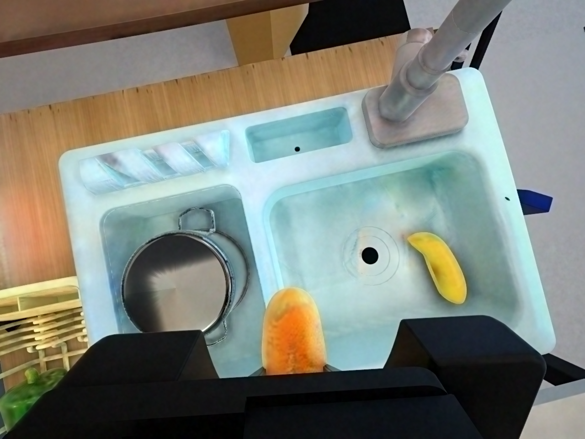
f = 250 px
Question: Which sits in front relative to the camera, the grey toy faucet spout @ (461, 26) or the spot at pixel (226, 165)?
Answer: the grey toy faucet spout @ (461, 26)

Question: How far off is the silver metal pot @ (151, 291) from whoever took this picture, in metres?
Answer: about 0.19 m

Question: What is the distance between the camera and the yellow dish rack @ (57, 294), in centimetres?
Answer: about 26 cm

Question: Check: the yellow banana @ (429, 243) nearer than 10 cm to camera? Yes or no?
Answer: no

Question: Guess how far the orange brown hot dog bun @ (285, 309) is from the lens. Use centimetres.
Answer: about 13 cm

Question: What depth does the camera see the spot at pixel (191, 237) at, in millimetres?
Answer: about 194 mm

